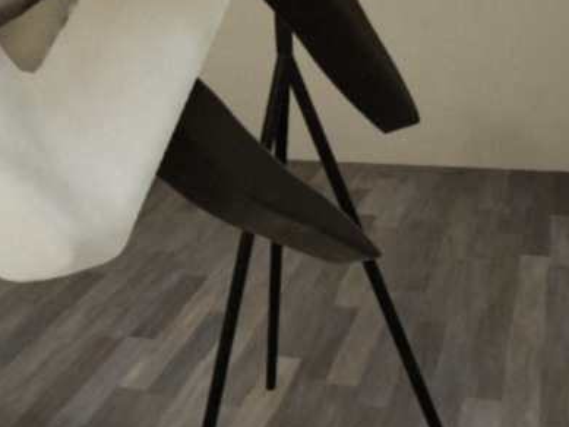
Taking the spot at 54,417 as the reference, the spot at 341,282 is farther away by 47 cm.
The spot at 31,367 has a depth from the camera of 184 cm.
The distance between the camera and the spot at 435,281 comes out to 212 cm.
